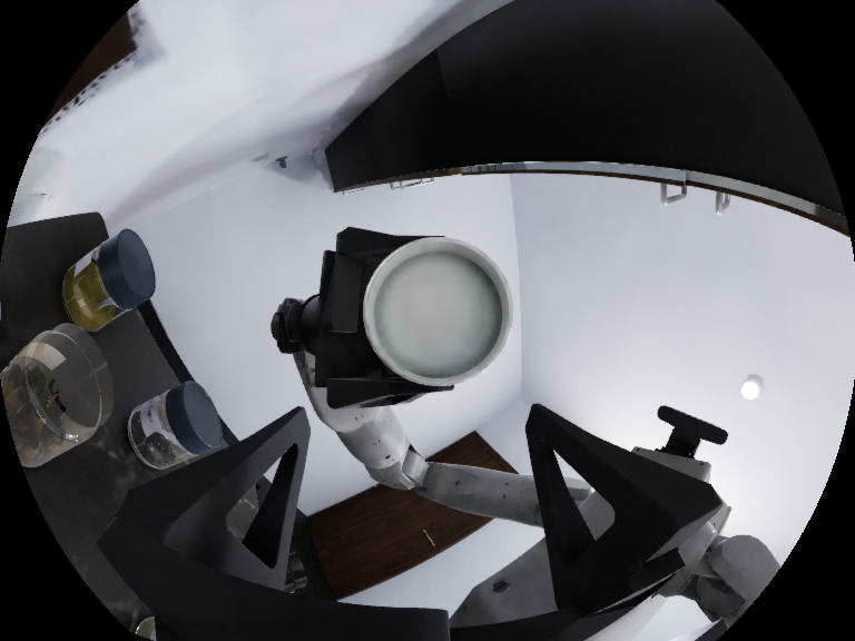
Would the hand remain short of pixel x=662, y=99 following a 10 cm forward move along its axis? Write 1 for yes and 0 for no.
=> 1
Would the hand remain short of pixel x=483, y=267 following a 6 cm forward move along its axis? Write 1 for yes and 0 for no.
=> 1
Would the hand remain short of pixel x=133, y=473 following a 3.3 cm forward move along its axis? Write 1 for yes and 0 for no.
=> 0
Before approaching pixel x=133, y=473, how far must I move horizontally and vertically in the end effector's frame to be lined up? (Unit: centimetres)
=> Shift 32.3 cm left and 14.9 cm down.
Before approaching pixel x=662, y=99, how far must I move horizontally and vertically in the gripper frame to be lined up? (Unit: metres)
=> Go 0.281 m right and 0.229 m up.
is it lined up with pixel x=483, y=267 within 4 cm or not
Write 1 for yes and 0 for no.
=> 0
